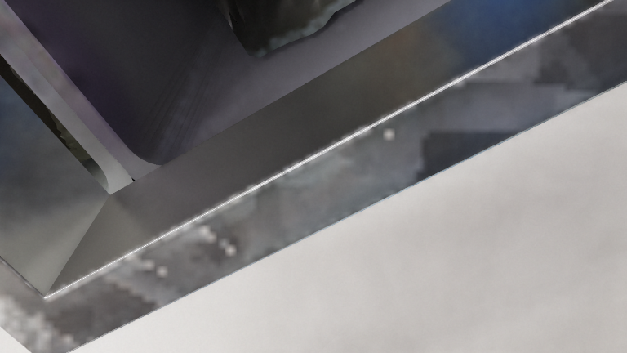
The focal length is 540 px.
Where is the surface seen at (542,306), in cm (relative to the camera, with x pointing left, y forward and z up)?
(-5.7, 13.5, -3.2)

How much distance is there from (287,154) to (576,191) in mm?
64

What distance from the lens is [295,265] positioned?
129 millimetres

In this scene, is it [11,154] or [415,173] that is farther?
[11,154]

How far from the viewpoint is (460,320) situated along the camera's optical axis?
137mm

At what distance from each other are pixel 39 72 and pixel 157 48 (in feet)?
0.471

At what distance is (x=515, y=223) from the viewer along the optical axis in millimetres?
123

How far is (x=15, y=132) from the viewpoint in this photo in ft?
0.495

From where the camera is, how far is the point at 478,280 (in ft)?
0.430

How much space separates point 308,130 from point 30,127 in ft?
0.283

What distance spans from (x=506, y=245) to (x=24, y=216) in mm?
120

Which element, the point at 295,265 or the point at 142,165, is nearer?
the point at 295,265

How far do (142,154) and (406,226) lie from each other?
0.327 meters

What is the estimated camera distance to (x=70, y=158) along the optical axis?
167 mm

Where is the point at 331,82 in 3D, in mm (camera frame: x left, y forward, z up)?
(-5, 144, 25)

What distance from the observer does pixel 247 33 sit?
1.480 feet

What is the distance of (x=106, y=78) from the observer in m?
0.415

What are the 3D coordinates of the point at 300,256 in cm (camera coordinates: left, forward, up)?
(0.3, 12.8, -1.9)

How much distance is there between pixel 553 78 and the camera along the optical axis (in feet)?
0.343

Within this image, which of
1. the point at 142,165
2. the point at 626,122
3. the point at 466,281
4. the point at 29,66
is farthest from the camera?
the point at 142,165

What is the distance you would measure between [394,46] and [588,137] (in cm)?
5.1

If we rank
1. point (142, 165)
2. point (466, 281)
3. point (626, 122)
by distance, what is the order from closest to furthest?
point (626, 122)
point (466, 281)
point (142, 165)
